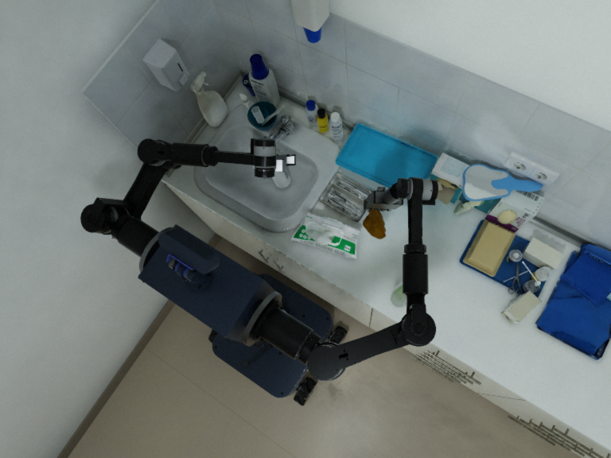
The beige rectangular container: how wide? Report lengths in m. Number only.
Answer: 0.12
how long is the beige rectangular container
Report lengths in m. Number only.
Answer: 0.18
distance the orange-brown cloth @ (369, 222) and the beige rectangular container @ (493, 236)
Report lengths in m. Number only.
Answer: 0.46
